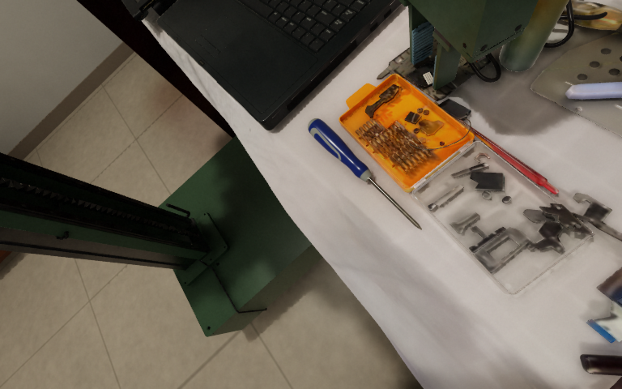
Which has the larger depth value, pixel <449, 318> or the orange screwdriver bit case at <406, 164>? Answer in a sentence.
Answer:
Between pixel <449, 318> and the orange screwdriver bit case at <406, 164>, the one lying at greater depth is the orange screwdriver bit case at <406, 164>.
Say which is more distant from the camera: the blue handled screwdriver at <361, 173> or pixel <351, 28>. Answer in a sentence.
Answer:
When the blue handled screwdriver at <361, 173> and pixel <351, 28> are compared by camera distance, the farther is pixel <351, 28>.
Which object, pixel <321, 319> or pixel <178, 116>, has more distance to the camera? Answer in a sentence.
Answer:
Seen from the camera, of pixel <321, 319> and pixel <178, 116> the further one is pixel <178, 116>.
